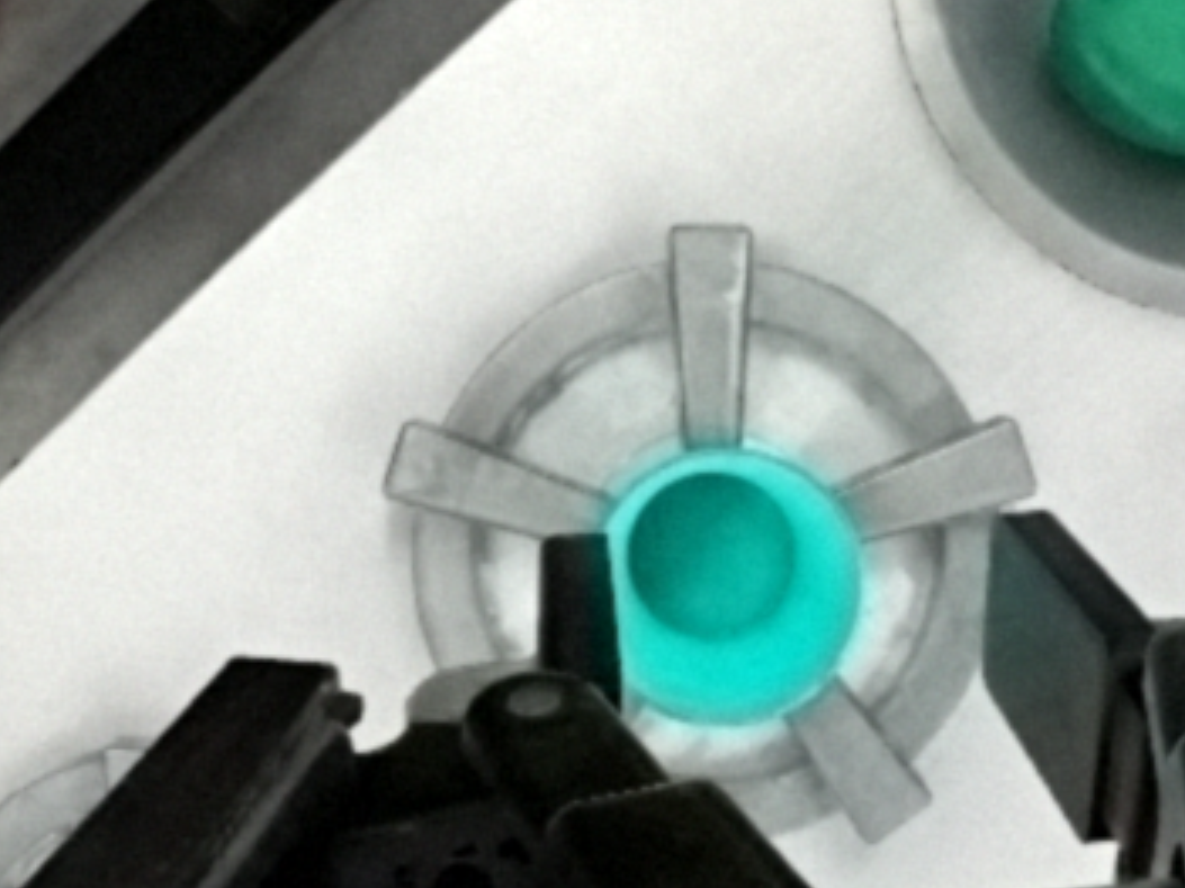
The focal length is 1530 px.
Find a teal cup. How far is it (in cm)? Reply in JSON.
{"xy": [747, 639], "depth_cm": 31.6}
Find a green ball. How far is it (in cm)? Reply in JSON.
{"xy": [1176, 35], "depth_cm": 34.9}
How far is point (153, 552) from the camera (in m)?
0.349
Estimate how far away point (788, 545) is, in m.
0.326
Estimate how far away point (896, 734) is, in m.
0.324
